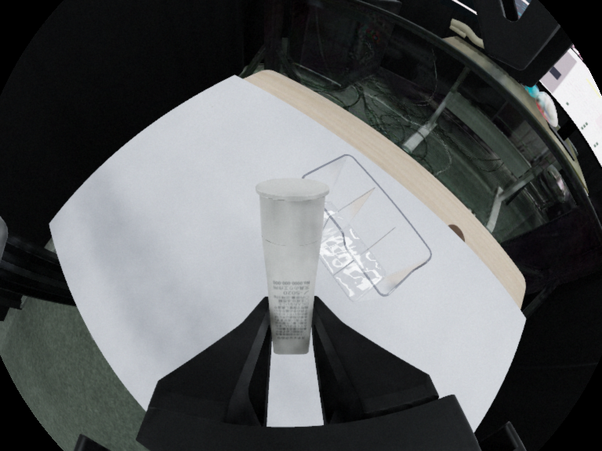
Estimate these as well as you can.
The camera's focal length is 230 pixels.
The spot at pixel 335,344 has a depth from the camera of 6.0 cm.
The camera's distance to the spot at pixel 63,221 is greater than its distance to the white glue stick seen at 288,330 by 14.1 cm.
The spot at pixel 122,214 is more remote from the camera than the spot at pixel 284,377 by 4.9 cm.
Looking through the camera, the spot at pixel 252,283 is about 25.3 cm away.
